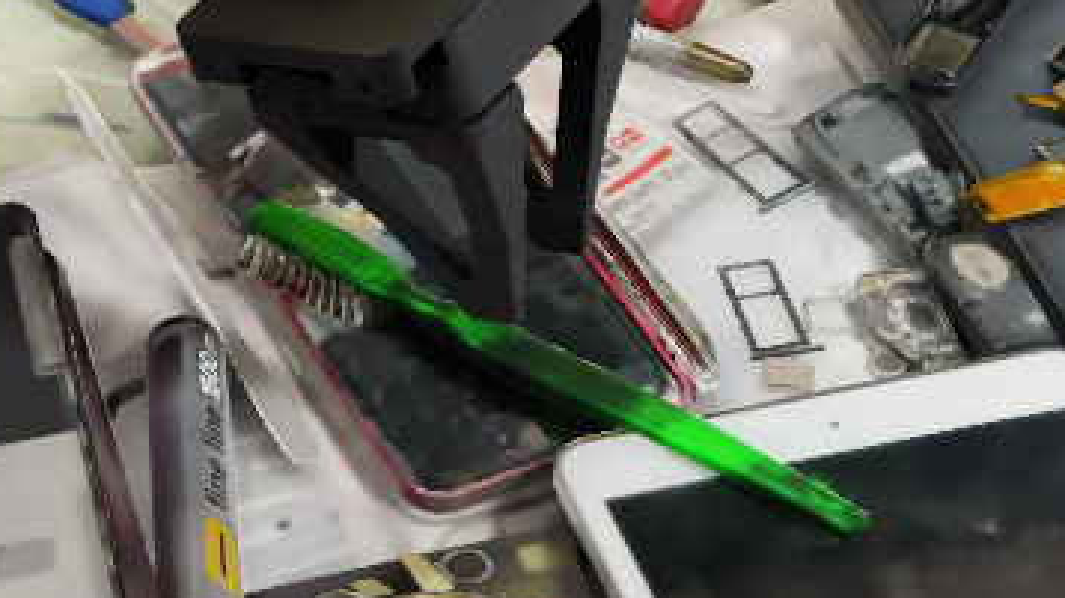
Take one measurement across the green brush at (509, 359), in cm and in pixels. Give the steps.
True size ≈ 17.1 cm
Opposite edges: (247, 228), (859, 534)
Size in pixels = √((859 - 247)² + (534 - 228)²) = 684 px
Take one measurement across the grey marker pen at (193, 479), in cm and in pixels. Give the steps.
True size ≈ 1.9 cm
Opposite edges: (151, 482), (234, 477)
Size in pixels = √((234 - 151)² + (482 - 477)²) = 83 px
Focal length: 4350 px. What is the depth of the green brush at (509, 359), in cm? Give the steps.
Depth = focal length · true size / size in pixels = 4350 · 17.1 / 684 = 108.8 cm
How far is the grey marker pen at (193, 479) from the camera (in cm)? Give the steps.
Depth = focal length · true size / size in pixels = 4350 · 1.9 / 83 = 99.6 cm
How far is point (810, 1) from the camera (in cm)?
117.5
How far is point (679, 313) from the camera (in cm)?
107.1
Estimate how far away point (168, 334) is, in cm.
103.9
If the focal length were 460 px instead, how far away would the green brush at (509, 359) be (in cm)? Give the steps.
Depth = focal length · true size / size in pixels = 460 · 17.1 / 684 = 11.5 cm
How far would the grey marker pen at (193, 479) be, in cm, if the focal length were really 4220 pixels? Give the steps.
Depth = focal length · true size / size in pixels = 4220 · 1.9 / 83 = 96.6 cm
